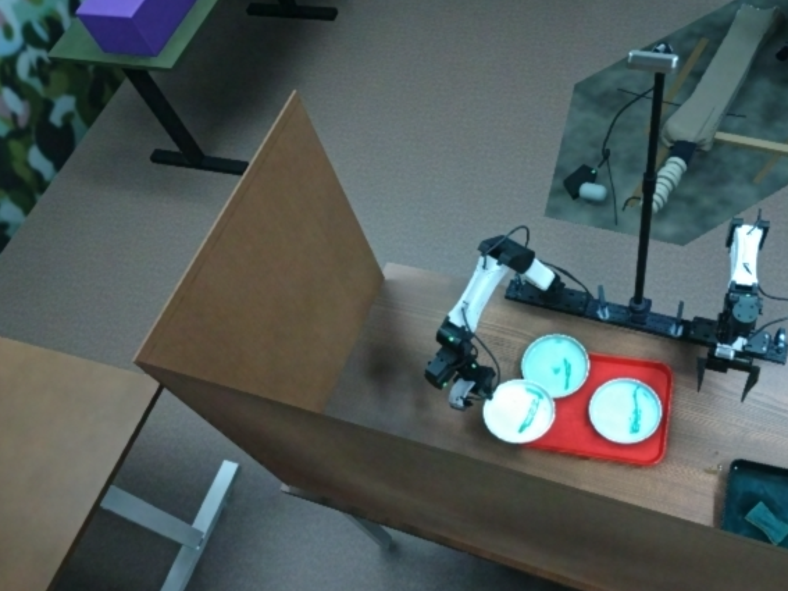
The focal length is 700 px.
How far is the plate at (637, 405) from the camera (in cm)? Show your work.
Actual size ~ 18.2 cm
Opposite edges: (601, 386), (649, 435)
Size in the image = sqrt((649 - 601)**2 + (435 - 386)**2) = 69 px
Distance = focal length * actual size / size in the image = 700 * 18.2 / 69 = 184.6 cm
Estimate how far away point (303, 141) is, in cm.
167.3
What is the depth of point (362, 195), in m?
3.447
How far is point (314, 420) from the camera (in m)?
1.253
